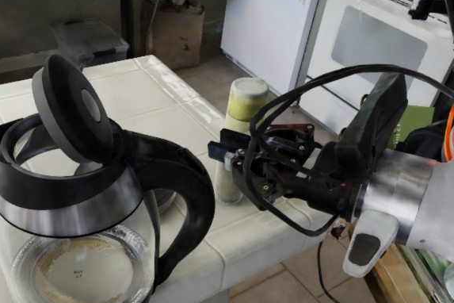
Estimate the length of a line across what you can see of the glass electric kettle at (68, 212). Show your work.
Physical size ≈ 18.7 cm
Endpoints: (9, 288), (133, 131)
Size in the image = sqrt((133 - 9)^2 + (288 - 131)^2) = 200 px
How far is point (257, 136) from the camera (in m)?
0.324
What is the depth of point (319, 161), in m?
0.441
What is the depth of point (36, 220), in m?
0.358
